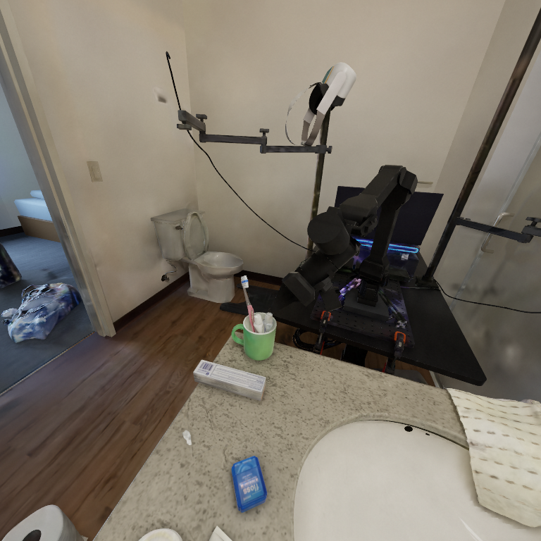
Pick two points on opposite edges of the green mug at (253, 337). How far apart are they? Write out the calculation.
Physical span ≈ 10.3 cm
Edges: (231, 334), (274, 340)
Span in pixels = √((274 - 231)² + (340 - 334)²) = 43 px
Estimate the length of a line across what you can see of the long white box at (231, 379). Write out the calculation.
Physical span ≈ 14.6 cm
Edges: (195, 369), (264, 389)
Span in pixels = √((264 - 195)² + (389 - 369)²) = 72 px
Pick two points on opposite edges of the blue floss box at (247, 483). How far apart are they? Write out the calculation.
Physical span ≈ 4.2 cm
Edges: (233, 487), (263, 480)
Span in pixels = √((263 - 233)² + (487 - 480)²) = 31 px
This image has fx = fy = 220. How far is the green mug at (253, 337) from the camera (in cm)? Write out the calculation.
Depth = focal length × physical span / span in pixels = 220 × 10.3 / 43 = 52.7 cm
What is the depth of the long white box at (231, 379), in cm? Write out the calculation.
Depth = focal length × physical span / span in pixels = 220 × 14.6 / 72 = 44.6 cm
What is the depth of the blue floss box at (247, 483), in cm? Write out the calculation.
Depth = focal length × physical span / span in pixels = 220 × 4.2 / 31 = 29.8 cm
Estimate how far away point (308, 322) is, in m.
0.719
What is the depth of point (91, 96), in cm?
126.7
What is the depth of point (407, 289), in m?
0.954
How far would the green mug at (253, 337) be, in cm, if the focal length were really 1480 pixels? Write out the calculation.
Depth = focal length × physical span / span in pixels = 1480 × 10.3 / 43 = 354.5 cm
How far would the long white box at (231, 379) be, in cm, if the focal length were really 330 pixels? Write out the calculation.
Depth = focal length × physical span / span in pixels = 330 × 14.6 / 72 = 66.9 cm
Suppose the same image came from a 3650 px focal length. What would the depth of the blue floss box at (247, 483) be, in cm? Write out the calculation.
Depth = focal length × physical span / span in pixels = 3650 × 4.2 / 31 = 494.5 cm
